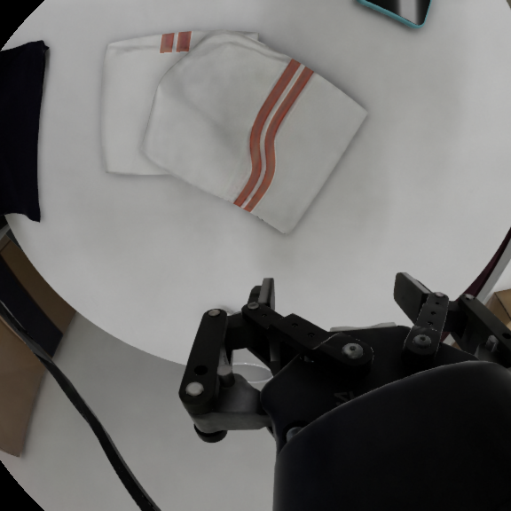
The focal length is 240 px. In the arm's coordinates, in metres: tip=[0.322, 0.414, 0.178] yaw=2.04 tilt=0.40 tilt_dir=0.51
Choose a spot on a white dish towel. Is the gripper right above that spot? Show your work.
White dish towel: pixel (240, 93)
Spot straight below the gripper: (314, 204)
Error right in the image ≈ -0.064 m
Error up in the image ≈ 0.122 m
Image right, in the arm's axes = (cos(yaw), sin(yaw)) = (cos(2.04), sin(2.04)) = (-0.452, 0.892)
Image up, in the arm's axes = (-sin(yaw), cos(yaw)) = (-0.892, -0.452)
Move = error right × image right + error up × image up = -0.064 × (-0.452, 0.892) + 0.122 × (-0.892, -0.452) = (-0.080, -0.112) m
New position = tip + move = (0.322, 0.414) + (-0.080, -0.112) = (0.242, 0.302) m
Length of the move = √((-0.080)² + (-0.112)²) = 0.138 m
Lined up (within 0.02 m)? 0.138 ≥ 0.02, so no
